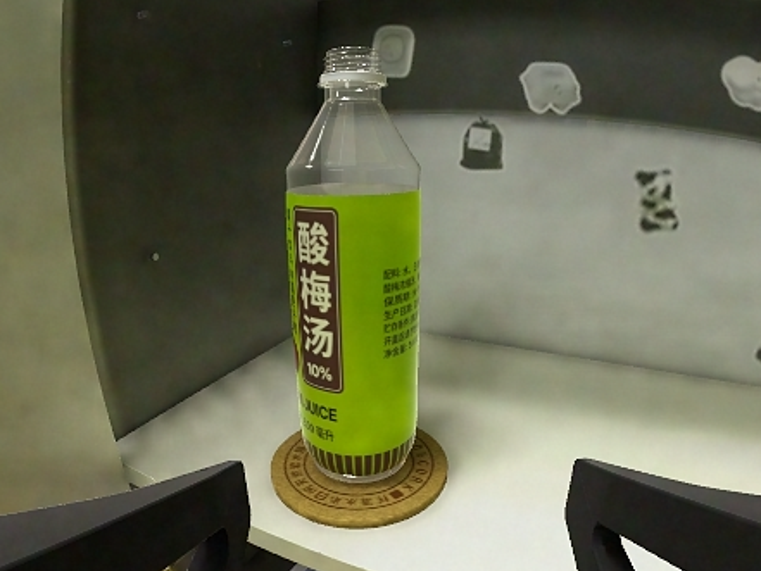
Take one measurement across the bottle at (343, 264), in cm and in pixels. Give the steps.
Real size ≈ 6.0 cm
Edges: (288, 264), (421, 264)
Size in pixels = 421 - 288 = 133 px
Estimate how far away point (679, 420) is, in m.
0.316
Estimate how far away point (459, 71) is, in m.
0.379
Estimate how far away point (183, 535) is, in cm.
6.2
